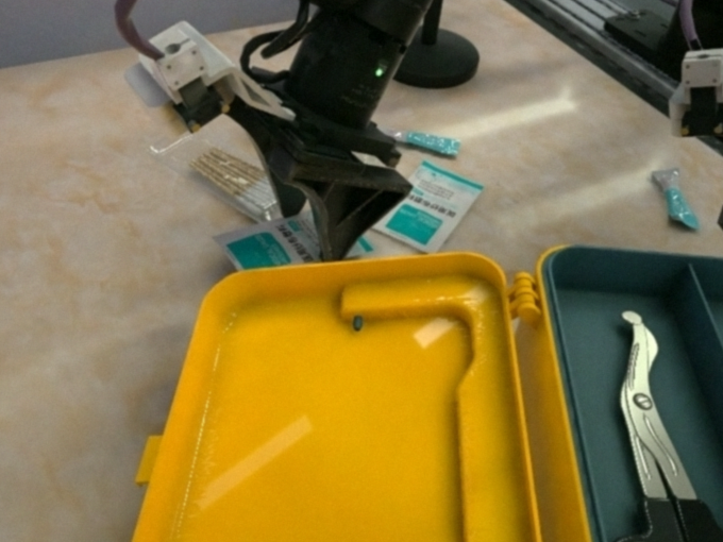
Along the optical axis, the teal silver small packet seen at (672, 178) lies beyond the black handled bandage scissors seen at (665, 520) by 321 mm.
Along the camera's viewing axis, the point at (315, 483) is 292 mm out.
In the depth comparison of the point at (130, 51) and the point at (486, 166), the closer one is the point at (486, 166).
In this image, the depth of the point at (691, 147) is roughly 625 mm.
In this image, the depth of the point at (694, 80) is roughly 364 mm.
Taking depth into account, the black handled bandage scissors seen at (665, 520) and the teal silver small packet seen at (672, 178) are 398 mm apart.
The distance from the point at (130, 51) to the point at (486, 166) is 381 mm.
The z-distance from the camera to the point at (230, 17) is 787 mm.
